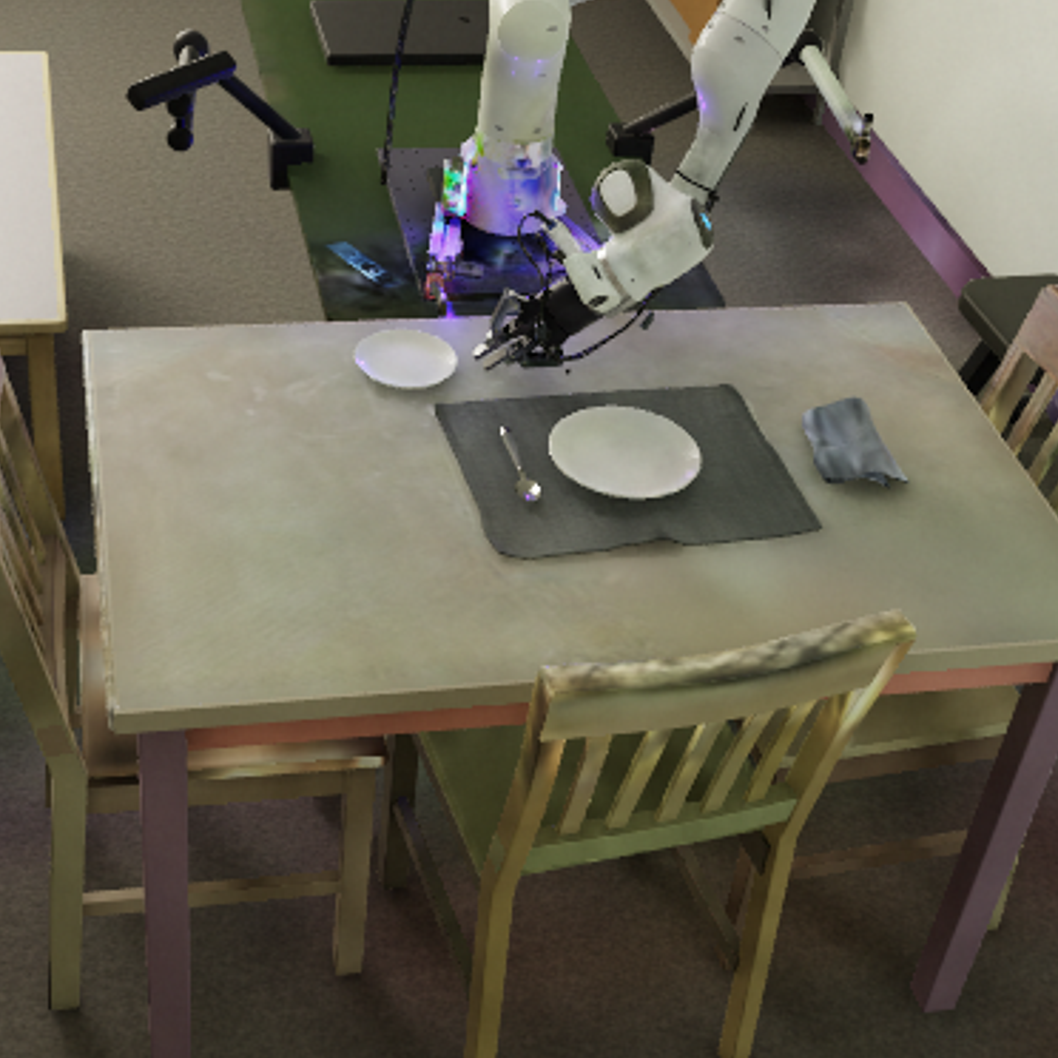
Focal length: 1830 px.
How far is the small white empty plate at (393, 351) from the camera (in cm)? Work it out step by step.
Physical span: about 13.9 cm
Edge pixels: (356, 359), (457, 359)
Span in pixels = 457 - 356 = 101 px
Depth = focal length * physical span / span in pixels = 1830 * 13.9 / 101 = 251.9 cm
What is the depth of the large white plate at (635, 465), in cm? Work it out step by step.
Physical span: about 19.5 cm
Edge pixels: (549, 452), (698, 452)
Span in pixels = 698 - 549 = 149 px
Depth = focal length * physical span / span in pixels = 1830 * 19.5 / 149 = 239.5 cm
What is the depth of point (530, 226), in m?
2.728
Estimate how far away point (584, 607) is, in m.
2.147
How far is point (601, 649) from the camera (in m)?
2.091
